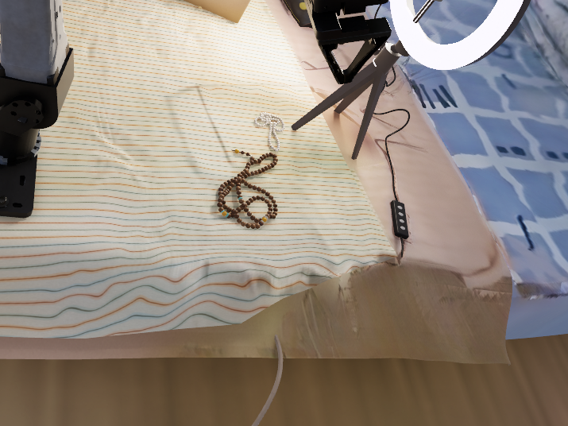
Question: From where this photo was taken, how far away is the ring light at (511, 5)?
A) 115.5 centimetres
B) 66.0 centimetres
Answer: B

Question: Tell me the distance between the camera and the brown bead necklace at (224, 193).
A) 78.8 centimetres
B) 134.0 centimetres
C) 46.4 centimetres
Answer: A

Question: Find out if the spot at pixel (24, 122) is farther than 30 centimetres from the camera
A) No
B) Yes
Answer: B

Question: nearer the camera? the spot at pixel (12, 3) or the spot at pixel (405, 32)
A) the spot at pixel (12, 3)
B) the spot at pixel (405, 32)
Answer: A

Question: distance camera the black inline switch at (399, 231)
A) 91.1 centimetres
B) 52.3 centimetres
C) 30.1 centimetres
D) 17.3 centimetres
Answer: A

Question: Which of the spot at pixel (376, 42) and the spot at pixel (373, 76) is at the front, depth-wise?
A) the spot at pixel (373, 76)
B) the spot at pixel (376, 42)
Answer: B

